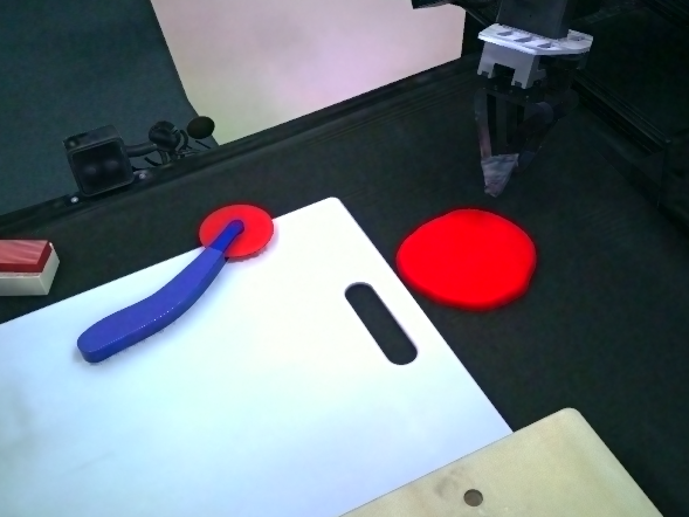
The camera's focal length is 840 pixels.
depth of the toy cutter at pixel column 249, row 227: 67.1 cm
point column 26, row 104 depth value: 111.8 cm
distance camera to the white block at pixel column 14, row 282: 64.4 cm
the red dough at pixel column 457, row 242 camera distance: 65.3 cm
distance between point column 105, row 165 and the white block at pixel column 14, row 282: 12.6 cm
spatial distance the red dough at pixel column 457, row 242 to point column 544, row 146: 15.3 cm
